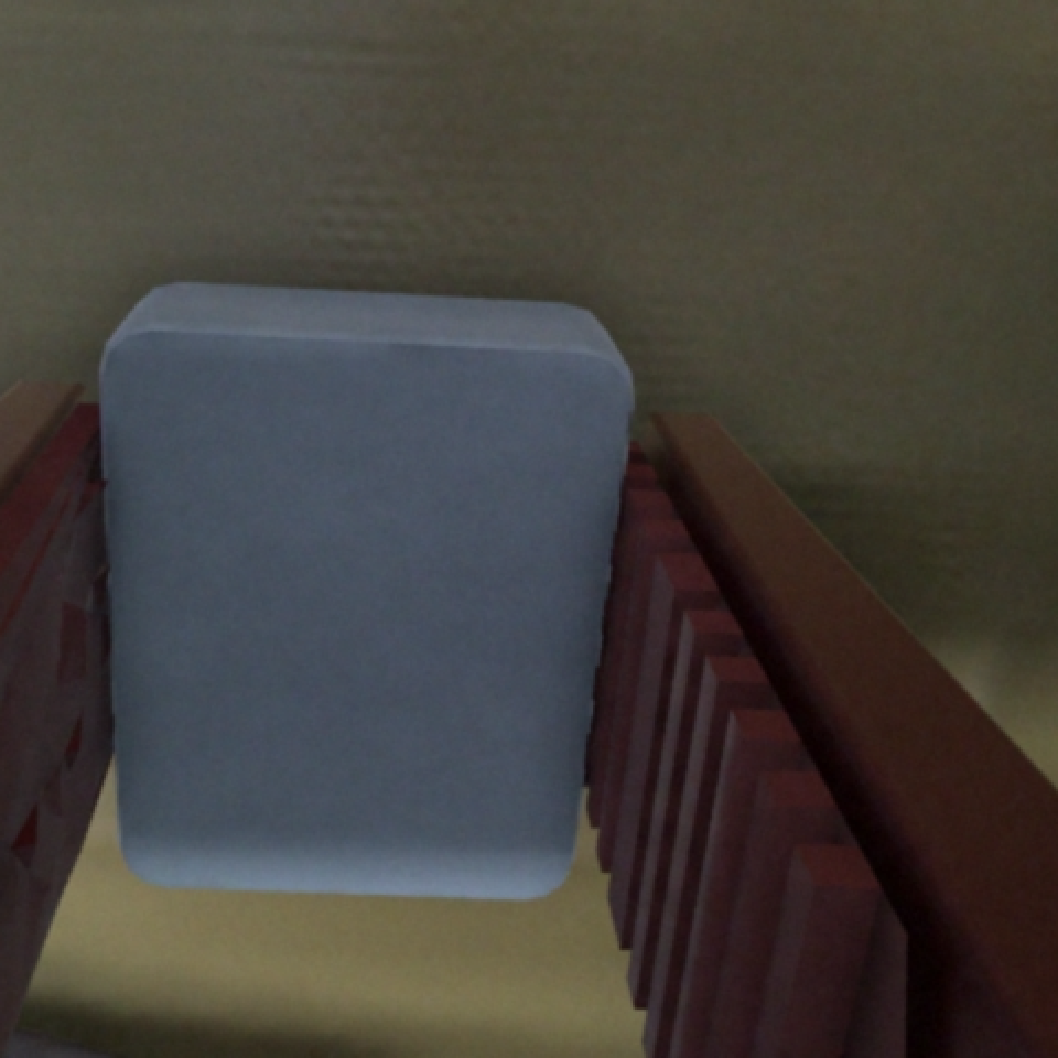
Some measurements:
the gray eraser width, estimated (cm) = 3
